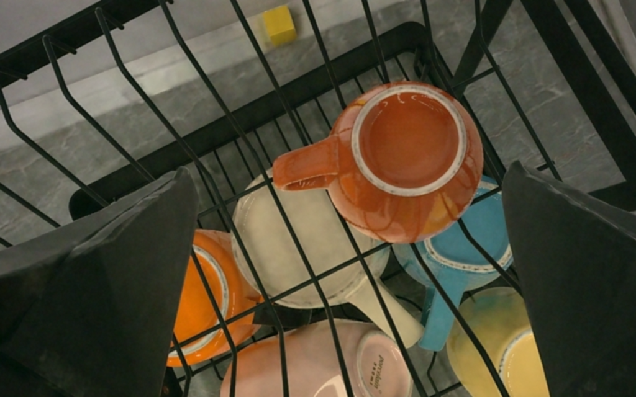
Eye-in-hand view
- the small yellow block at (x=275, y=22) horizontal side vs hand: Left
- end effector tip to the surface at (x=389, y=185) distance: 4.1 centimeters
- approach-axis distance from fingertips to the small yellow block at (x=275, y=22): 26.9 centimeters
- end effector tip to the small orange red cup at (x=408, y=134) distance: 4.9 centimeters
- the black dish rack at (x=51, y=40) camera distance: 20.2 centimeters
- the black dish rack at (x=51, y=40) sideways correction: 10.7 centimeters to the left
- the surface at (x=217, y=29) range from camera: 46.9 centimeters
